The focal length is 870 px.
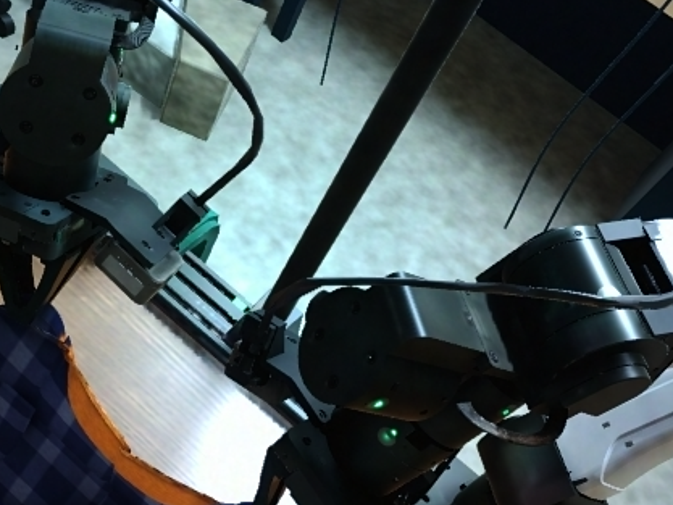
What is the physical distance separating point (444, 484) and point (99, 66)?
18.93 inches

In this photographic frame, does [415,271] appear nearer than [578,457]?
No

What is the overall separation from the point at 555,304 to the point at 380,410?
0.097 m

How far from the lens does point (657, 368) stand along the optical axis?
17.16 inches

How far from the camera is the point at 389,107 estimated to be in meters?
0.565

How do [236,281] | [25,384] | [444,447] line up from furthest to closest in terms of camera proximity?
[236,281]
[25,384]
[444,447]

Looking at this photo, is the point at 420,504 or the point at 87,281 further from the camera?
the point at 87,281

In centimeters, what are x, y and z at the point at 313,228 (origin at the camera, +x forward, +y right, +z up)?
(66.4, -1.7, 1.9)

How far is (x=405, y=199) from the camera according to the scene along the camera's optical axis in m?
2.128

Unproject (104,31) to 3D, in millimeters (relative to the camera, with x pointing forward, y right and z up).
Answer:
(431, -117, 111)

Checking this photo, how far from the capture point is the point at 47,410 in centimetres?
60.3

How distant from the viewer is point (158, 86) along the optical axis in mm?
1952

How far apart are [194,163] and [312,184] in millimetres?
284

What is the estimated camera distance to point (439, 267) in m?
2.031

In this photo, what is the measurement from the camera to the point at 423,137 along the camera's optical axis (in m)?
2.299

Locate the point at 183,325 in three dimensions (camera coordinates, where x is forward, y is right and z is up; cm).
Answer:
(77.5, -13.8, -6.5)

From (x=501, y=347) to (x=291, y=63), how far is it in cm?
194.5

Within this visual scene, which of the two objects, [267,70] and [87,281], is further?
[267,70]

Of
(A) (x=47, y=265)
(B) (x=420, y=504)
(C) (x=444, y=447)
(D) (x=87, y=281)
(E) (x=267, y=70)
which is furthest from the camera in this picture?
(E) (x=267, y=70)

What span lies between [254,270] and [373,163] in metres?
1.235

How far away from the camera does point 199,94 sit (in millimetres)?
1886

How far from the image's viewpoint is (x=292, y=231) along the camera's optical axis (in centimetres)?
192.5

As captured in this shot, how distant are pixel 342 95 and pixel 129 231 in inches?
71.35
